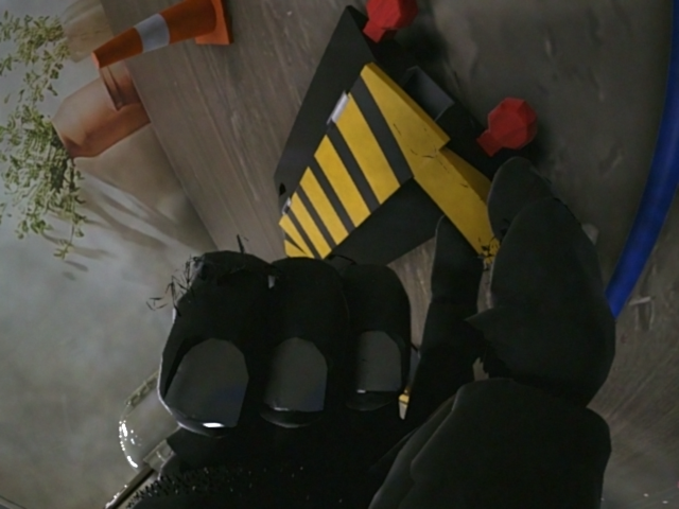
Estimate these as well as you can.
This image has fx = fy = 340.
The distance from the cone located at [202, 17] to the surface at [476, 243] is 18.4 cm.
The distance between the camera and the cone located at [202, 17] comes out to 14.7 cm.
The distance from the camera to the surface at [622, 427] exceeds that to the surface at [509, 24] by 6.2 cm.
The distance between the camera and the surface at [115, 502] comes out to 23.7 cm.
